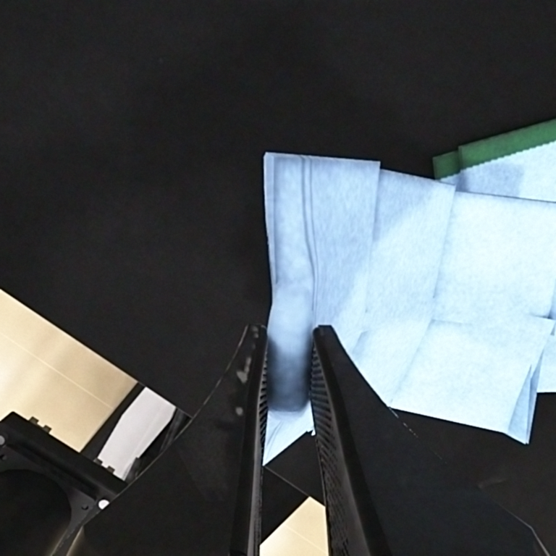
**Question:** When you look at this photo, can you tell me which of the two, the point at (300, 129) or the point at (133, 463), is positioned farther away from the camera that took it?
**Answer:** the point at (133, 463)

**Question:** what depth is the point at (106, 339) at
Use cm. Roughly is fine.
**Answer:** 30 centimeters

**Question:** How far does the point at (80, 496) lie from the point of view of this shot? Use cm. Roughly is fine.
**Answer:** 28 centimeters

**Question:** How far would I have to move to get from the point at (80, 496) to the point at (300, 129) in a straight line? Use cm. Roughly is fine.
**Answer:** 32 centimeters

